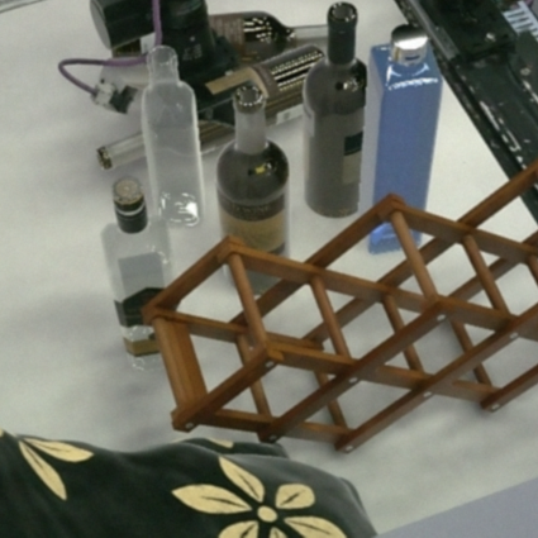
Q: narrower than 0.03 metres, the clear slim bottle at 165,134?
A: no
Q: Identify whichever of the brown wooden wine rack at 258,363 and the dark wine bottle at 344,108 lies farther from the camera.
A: dark wine bottle
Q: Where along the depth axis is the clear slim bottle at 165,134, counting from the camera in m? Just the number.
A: 1.29
